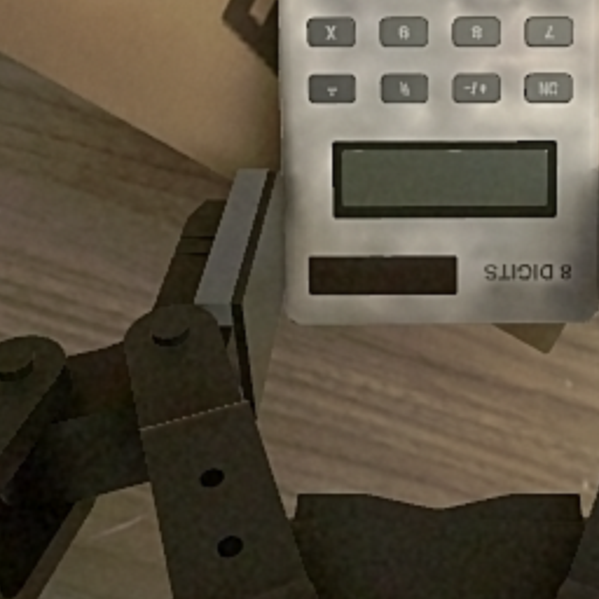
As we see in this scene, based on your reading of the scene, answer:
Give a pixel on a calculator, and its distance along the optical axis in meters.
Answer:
[424,122], 0.170 meters

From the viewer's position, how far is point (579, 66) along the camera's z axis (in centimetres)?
16.4

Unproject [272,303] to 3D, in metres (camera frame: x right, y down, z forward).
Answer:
(-0.004, 0.000, 0.169)

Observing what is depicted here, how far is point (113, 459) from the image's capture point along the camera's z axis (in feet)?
0.467

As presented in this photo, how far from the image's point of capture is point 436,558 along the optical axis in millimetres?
110

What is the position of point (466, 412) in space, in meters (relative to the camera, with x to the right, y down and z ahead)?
(0.048, 0.032, 0.301)

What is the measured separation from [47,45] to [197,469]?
0.373 ft

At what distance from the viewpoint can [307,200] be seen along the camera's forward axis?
0.177 metres

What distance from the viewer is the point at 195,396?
0.130m

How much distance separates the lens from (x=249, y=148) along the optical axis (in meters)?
0.201

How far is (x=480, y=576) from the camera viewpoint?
10.8cm

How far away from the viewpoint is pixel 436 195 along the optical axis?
0.174 m
